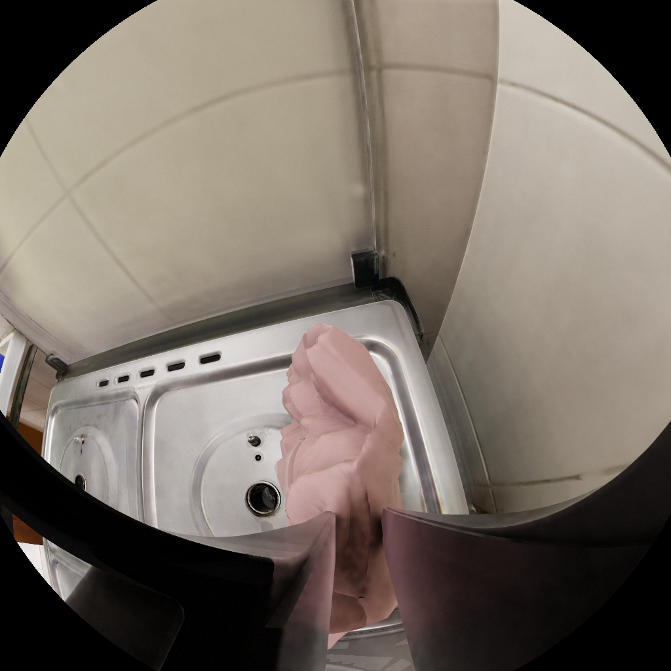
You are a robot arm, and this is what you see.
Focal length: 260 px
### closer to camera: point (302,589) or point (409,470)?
Point (302,589).

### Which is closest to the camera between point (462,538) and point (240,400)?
Point (462,538).

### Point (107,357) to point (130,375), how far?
8.0 centimeters.

